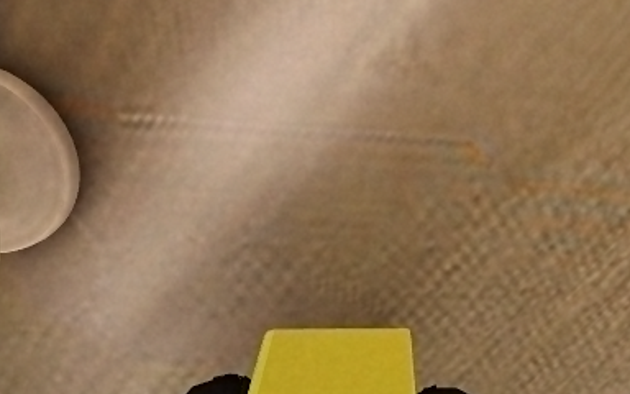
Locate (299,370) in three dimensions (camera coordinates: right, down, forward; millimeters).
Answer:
(-2, 30, 106)

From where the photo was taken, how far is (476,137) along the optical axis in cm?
12.6

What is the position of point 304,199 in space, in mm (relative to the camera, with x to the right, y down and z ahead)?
(-2, 0, 136)

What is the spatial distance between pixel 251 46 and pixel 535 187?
2.71 inches

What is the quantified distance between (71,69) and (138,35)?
0.02 metres

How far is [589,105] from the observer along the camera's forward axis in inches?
4.77

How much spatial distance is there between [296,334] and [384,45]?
6.0 centimetres

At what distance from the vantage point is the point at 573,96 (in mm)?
121

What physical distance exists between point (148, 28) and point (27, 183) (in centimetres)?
4.1

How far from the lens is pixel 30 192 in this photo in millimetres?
133

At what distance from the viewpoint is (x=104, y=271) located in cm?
14.8

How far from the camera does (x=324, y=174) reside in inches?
5.25

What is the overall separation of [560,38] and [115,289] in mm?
116

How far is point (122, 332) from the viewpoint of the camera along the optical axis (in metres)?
0.15

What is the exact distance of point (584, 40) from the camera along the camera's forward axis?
0.12m

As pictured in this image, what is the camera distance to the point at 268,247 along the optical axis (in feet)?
0.47

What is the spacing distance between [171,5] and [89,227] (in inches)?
2.15

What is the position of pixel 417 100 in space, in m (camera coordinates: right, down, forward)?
(0.022, -0.020, 0.125)
